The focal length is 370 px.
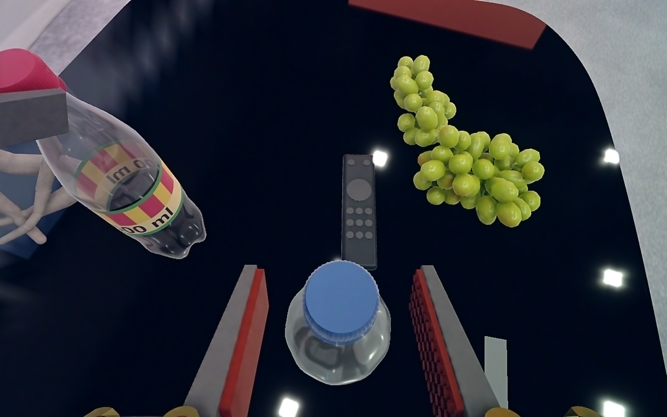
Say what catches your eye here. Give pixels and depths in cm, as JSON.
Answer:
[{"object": "dark grey remote control", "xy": [357, 241], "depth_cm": 38.3}, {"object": "beige figurine", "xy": [15, 164], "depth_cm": 39.8}, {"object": "red cap cola bottle", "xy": [157, 203], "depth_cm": 28.6}]

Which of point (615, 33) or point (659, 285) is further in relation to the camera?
point (615, 33)

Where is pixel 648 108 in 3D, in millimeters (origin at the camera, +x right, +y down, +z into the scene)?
(821, -260, 952)

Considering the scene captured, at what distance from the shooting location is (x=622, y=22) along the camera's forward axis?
109.1 centimetres

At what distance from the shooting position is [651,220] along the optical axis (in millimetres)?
817

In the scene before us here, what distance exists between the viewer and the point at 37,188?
1.247 ft

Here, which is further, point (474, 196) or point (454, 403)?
point (474, 196)

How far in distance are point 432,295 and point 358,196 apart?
27.9cm

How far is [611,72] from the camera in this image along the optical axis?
1.006 metres

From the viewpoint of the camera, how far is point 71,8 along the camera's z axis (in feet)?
3.656

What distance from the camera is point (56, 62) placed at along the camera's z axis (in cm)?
101.8

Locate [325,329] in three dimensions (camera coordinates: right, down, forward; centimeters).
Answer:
(-0.3, 4.5, 13.5)

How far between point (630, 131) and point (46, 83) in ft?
3.821

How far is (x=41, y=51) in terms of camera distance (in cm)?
103.6

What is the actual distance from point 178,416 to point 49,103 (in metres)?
0.167

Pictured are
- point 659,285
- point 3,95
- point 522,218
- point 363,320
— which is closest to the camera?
point 363,320

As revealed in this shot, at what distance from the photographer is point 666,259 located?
0.779m
